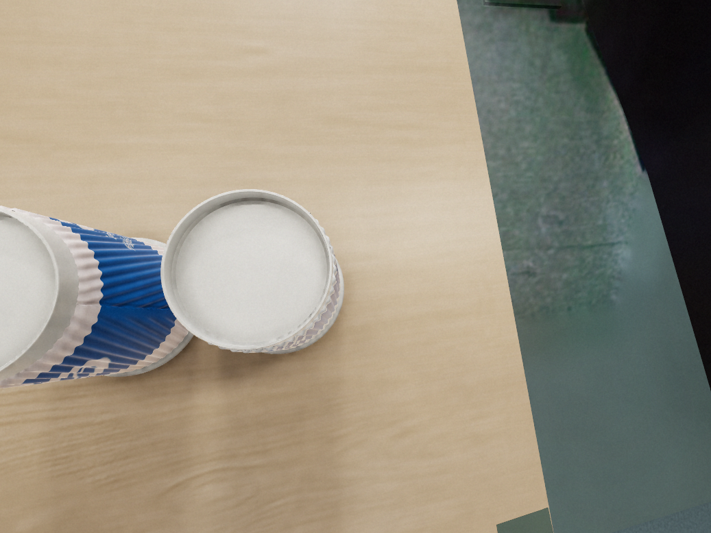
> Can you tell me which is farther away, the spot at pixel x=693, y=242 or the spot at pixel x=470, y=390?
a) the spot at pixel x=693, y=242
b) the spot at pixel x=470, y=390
a
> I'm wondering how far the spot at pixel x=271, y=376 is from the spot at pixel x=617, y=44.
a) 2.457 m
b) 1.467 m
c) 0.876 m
b
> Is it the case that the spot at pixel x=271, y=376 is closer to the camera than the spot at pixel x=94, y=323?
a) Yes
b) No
b
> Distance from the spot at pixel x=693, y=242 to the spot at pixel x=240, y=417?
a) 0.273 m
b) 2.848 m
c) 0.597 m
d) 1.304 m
d
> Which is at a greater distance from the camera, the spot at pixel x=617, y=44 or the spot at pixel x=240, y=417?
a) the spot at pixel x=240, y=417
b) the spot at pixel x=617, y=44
b
